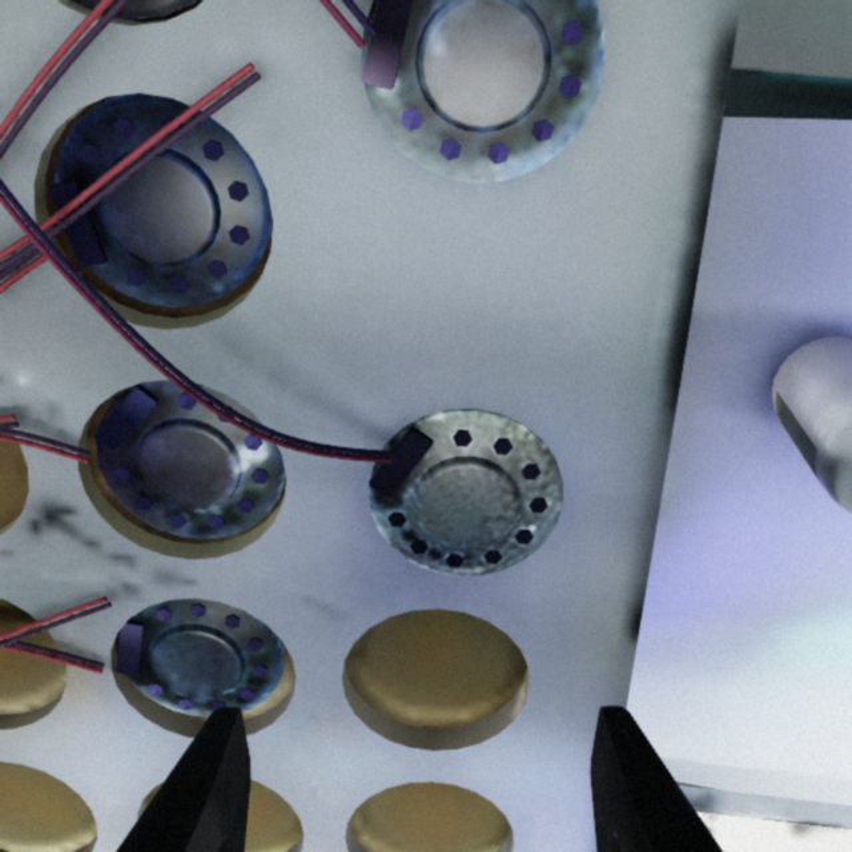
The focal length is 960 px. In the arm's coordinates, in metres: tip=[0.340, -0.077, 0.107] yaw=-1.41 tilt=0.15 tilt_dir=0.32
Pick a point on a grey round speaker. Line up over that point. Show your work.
Grey round speaker: pixel (470, 461)
Going straight down, the gripper lands at: (427, 570)
Gap right in the image: about 0.006 m
Gap up in the image: about 0.022 m
Image right, in the arm's axes = (cos(yaw), sin(yaw)) = (cos(-1.41), sin(-1.41)) = (0.160, -0.987)
Image up, in the arm's axes = (-sin(yaw), cos(yaw)) = (0.987, 0.160)
Move = gap right * image right + gap up * image up = 0.006 * (0.160, -0.987) + 0.022 * (0.987, 0.160) = (0.023, -0.002) m
Target = tip + move = (0.340, -0.077) + (0.023, -0.002) = (0.363, -0.079) m
Length of the move = sqrt(0.023^2 + (-0.002)^2) = 0.023 m
Lined up before moving (within 0.02 m)? 0.023 >= 0.02, so no
